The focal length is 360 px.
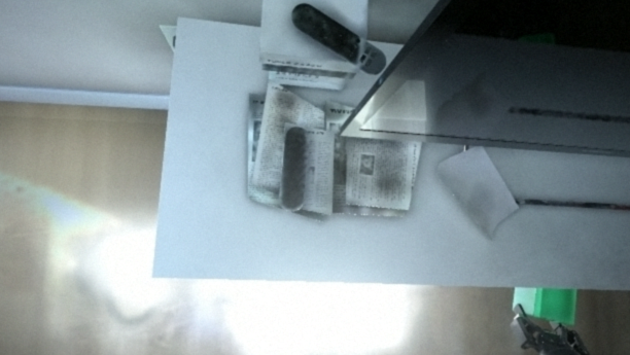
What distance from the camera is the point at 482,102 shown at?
43.7 cm

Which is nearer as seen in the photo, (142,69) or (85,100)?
(142,69)

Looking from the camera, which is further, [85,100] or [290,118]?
[85,100]

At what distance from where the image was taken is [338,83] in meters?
0.627

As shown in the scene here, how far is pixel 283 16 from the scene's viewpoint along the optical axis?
0.505 meters

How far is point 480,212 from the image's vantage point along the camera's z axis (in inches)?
25.95

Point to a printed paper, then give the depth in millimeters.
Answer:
[255, 190], 603 millimeters

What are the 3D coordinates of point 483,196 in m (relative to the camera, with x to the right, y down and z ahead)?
(0.312, 0.034, 0.659)

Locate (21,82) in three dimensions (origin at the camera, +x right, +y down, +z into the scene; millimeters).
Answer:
(-828, -267, 1007)

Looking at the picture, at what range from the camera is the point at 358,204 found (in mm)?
614

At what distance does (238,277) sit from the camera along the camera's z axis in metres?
0.596

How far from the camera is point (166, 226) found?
0.588 metres

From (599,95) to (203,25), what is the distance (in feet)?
1.957

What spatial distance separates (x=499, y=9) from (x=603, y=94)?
23.7 cm

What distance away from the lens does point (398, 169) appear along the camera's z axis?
2.071 feet

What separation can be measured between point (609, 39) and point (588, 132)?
30.0 cm

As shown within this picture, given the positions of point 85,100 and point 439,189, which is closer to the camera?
point 439,189

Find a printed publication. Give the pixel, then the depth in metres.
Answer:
(276, 107), 0.611 metres

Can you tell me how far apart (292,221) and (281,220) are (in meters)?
0.020
